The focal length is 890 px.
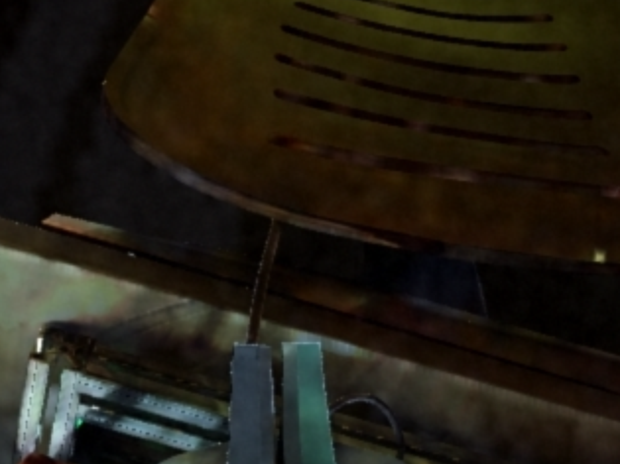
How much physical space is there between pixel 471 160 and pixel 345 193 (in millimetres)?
95

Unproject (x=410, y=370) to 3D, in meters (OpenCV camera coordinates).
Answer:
(0.064, 0.089, 0.594)

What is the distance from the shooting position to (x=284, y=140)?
19.97 inches

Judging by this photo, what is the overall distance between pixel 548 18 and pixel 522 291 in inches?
32.56

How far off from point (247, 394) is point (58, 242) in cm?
46.7

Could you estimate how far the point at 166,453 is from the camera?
63.0 centimetres

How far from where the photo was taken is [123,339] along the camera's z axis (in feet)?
1.96

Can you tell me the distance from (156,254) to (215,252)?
0.154 feet

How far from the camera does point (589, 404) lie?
1.993 ft

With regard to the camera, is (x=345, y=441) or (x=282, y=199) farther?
(x=345, y=441)

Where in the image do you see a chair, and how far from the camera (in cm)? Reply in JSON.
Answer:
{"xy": [538, 128], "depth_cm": 57.0}

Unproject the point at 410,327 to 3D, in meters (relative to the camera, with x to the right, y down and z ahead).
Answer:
(0.067, 0.063, 0.613)

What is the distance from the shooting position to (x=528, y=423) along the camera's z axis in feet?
2.00

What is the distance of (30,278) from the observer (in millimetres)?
578

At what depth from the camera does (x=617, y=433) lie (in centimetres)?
60.7

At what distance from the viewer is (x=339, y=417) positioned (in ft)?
1.98
